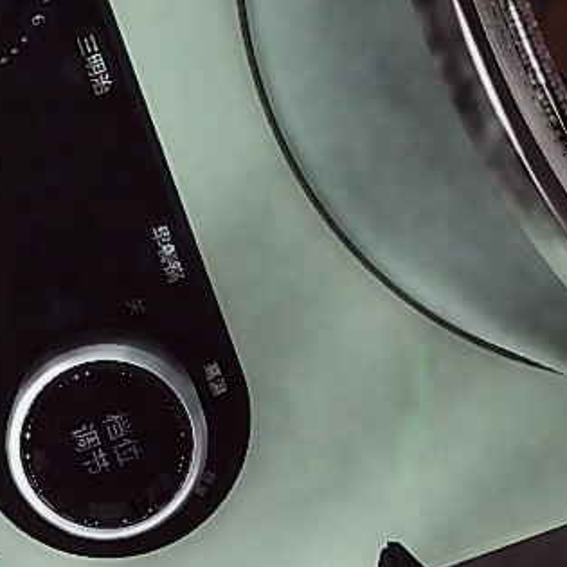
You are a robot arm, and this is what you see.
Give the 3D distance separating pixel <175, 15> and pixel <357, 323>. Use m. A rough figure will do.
0.06 m.
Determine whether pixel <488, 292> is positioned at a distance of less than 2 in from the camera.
Nope.
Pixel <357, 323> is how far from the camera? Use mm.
166 mm.
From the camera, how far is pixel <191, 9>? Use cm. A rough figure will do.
16 cm.
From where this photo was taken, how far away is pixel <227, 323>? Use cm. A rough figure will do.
16 cm.
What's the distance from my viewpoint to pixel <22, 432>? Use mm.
138 mm.
